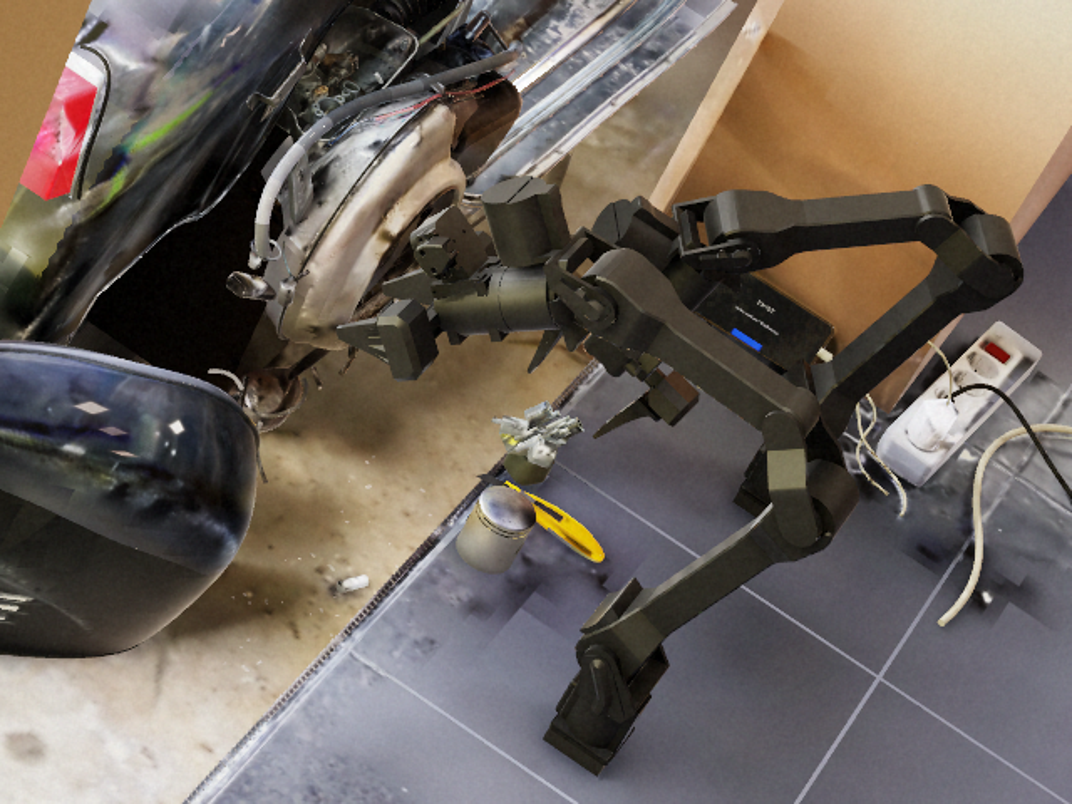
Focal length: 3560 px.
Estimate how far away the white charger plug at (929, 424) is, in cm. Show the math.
Real size ≈ 5.9 cm
Edges: (916, 445), (947, 398)
Size in pixels = √((947 − 916)² + (445 − 398)²) = 56 px
Distance from the camera = focal length × real size / size in pixels = 3560 × 5.9 / 56 = 375.1 cm
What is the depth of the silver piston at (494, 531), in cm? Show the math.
Real size ≈ 8.5 cm
Edges: (474, 569), (517, 491)
Size in pixels = √((517 − 474)² + (569 − 491)²) = 89 px
Distance from the camera = focal length × real size / size in pixels = 3560 × 8.5 / 89 = 340.0 cm
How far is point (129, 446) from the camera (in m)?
3.120
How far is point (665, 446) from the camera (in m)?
3.645
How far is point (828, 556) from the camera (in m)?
3.619
